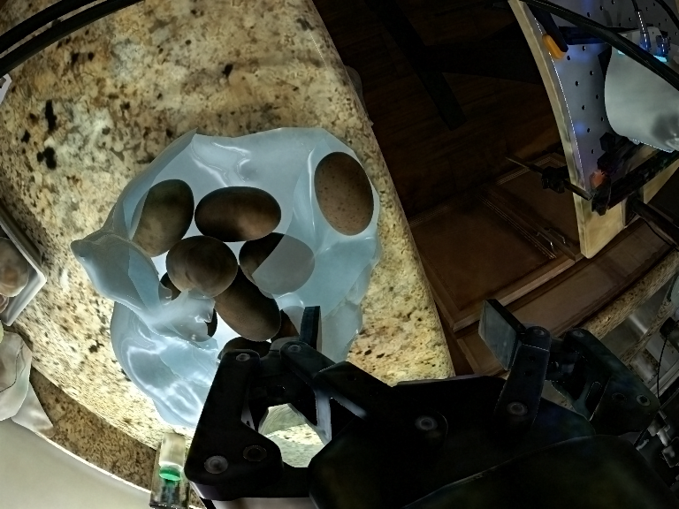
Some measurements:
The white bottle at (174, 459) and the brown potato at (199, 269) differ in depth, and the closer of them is the brown potato.
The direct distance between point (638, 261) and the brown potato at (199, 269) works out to 101.2cm.
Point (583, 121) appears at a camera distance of 31.5cm.
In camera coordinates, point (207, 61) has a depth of 19.2cm.
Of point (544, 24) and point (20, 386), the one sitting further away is point (20, 386).
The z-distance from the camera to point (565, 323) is 60.5cm.
